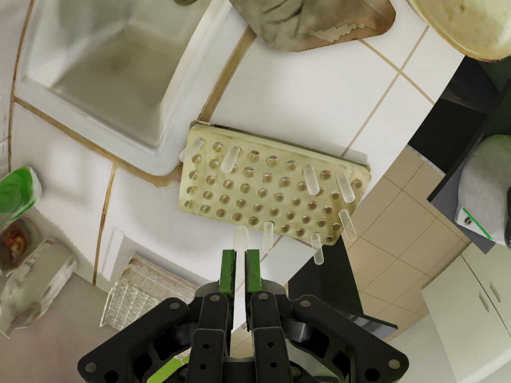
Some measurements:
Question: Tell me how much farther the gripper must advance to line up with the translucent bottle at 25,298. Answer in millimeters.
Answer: Close to 92 millimeters.

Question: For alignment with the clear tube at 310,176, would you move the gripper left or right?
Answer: My answer: right.

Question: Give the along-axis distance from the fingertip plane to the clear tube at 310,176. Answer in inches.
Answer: Estimated 4.3 inches.

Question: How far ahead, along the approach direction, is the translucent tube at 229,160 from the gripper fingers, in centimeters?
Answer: 10.3 centimeters forward.

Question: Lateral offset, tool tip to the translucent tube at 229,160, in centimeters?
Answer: 1.0 centimeters to the left, more or less.

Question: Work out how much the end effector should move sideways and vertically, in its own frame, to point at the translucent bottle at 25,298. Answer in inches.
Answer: The gripper should go 15.2 inches to the left and 7.1 inches down.

